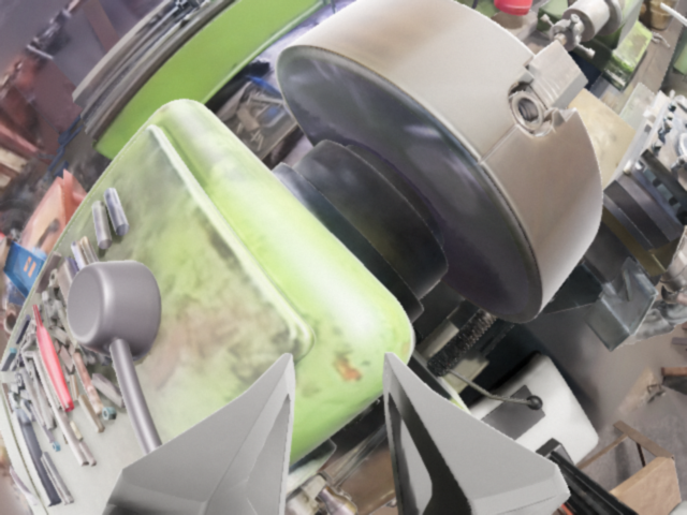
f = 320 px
Is the camera closer to the lathe chuck near (395, 90) than to point (662, 262)? Write 1 for yes and 0 for no.
Answer: 1
How much distance lies between point (357, 324) and the lathe chuck near (395, 90), point to point?
Answer: 14.0 centimeters
Tell me the distance between the camera and point (352, 44).
Answer: 18.0 centimeters
